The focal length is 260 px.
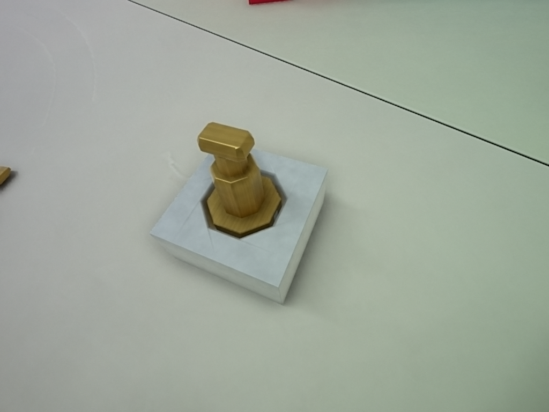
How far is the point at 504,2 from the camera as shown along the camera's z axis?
0.707 feet

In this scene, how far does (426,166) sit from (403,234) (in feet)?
0.138

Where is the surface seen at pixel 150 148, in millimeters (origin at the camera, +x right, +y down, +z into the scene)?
(-72, -33, 152)

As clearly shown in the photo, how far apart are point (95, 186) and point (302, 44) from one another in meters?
0.175

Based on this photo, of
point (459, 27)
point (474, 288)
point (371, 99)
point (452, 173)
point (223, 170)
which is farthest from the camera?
point (459, 27)

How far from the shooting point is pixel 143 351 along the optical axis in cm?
9.5

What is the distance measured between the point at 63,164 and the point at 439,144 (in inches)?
8.17

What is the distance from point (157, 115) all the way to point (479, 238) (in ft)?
0.606

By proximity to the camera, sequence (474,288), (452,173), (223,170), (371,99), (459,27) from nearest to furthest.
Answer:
1. (223,170)
2. (474,288)
3. (452,173)
4. (371,99)
5. (459,27)

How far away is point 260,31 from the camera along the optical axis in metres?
0.218

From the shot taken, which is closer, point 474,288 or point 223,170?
point 223,170

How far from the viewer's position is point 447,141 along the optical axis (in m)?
0.138

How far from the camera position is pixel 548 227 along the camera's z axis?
109 mm

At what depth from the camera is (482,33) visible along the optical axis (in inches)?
7.59

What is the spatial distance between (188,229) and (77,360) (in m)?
0.063

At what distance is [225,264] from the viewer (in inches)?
3.32

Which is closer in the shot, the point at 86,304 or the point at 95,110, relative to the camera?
the point at 86,304

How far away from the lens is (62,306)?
10.5 cm

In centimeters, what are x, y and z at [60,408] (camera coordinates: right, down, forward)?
(-7.1, 6.7, 8.7)

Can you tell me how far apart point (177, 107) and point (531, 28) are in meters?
0.260

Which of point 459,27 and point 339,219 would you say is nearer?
point 339,219

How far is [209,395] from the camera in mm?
86

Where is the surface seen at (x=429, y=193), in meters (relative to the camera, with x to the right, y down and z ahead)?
(0.072, -0.006, 0.122)
